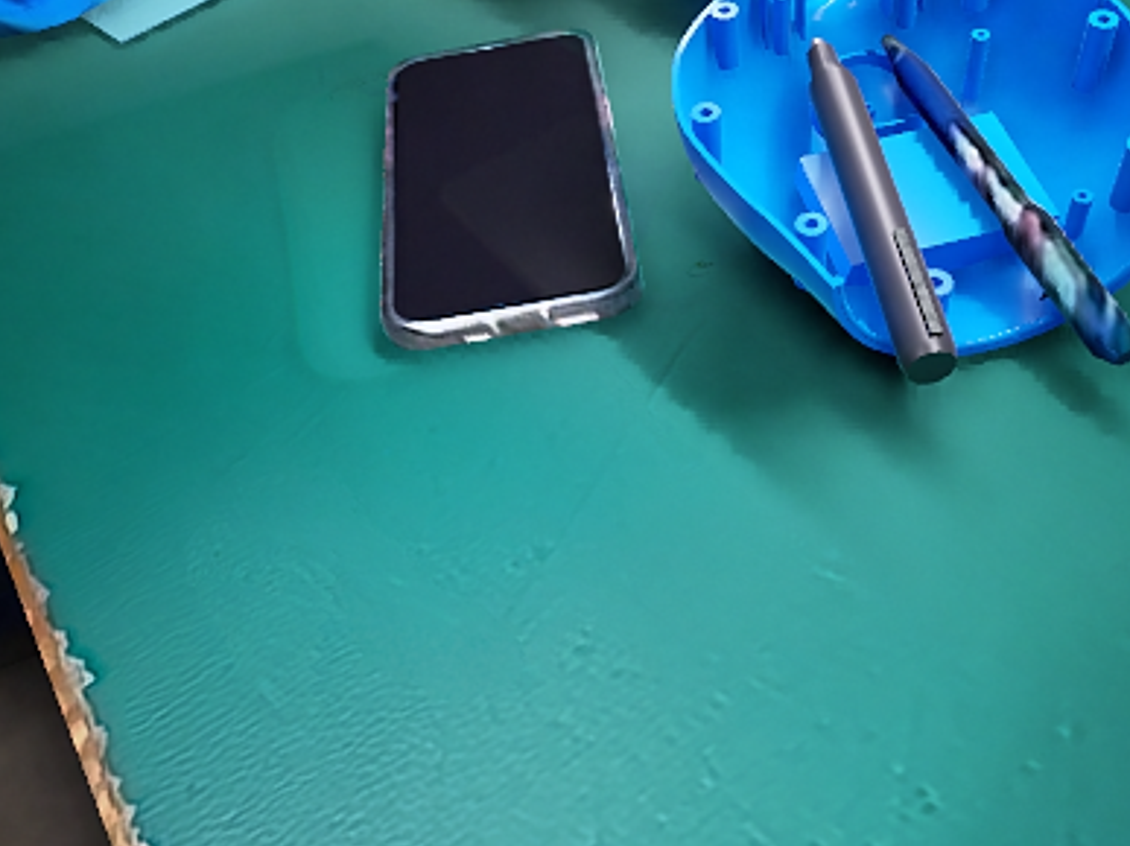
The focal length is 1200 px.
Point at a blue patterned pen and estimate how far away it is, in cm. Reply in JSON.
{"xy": [1011, 205], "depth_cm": 33.2}
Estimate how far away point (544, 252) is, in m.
0.377
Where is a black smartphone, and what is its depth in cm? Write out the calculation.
Location: (474, 231)
Endpoints: (382, 209), (621, 166)
Span in the image = √((621 − 382)² + (209 − 166)²) = 243 px
Real span ≈ 8.2 cm
Depth = focal length × real span / span in the image = 1200 × 8.2 / 243 = 40.5 cm
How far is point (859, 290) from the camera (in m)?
0.349
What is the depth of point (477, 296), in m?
0.367
